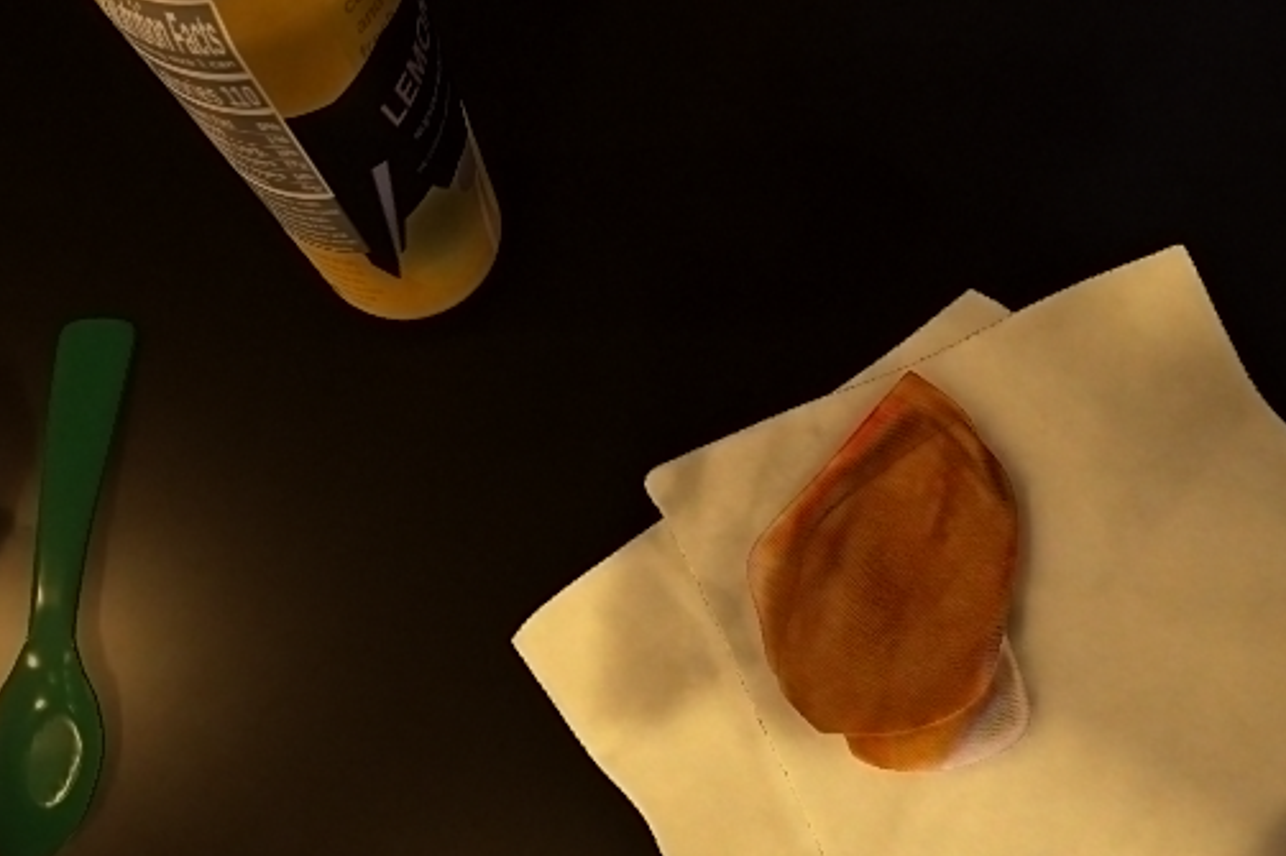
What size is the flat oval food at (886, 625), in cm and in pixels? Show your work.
True size ≈ 9.6 cm
Opposite edges: (873, 411), (896, 771)
Size in the image = √((896 − 873)² + (771 − 411)²) = 361 px
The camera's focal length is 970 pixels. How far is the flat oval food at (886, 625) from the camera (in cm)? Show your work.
Distance = focal length × true size / size in the image = 970 × 9.6 / 361 = 25.8 cm
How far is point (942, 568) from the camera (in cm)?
25.4
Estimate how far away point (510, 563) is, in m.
0.274
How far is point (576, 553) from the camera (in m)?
0.273
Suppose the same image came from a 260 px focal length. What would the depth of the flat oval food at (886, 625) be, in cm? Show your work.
Distance = focal length × true size / size in the image = 260 × 9.6 / 361 = 6.9 cm
